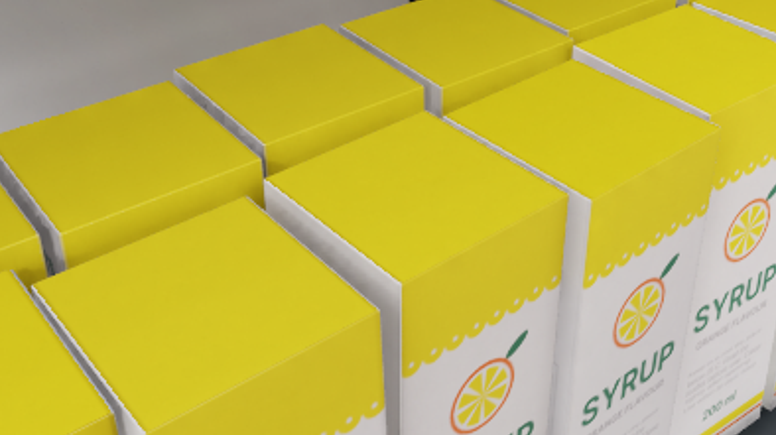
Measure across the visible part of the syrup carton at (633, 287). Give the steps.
Actual size ~ 13.0 cm
Edge pixels: (563, 63), (673, 413)
Apparent size = sqrt((673 - 563)**2 + (413 - 63)**2) = 367 px
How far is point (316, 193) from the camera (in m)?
0.288
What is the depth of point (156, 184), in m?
0.292
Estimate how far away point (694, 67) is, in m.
0.353
